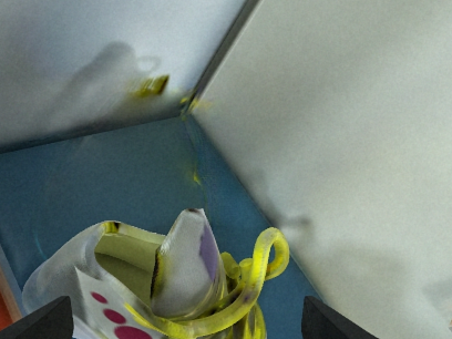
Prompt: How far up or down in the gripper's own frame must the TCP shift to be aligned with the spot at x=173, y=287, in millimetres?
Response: 14 mm down.

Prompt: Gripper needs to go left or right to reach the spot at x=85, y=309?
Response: Left.

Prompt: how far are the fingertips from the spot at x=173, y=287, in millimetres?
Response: About 34 mm.

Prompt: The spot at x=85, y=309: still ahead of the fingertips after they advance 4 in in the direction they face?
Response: No.

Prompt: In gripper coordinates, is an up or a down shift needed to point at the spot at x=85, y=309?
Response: Down.

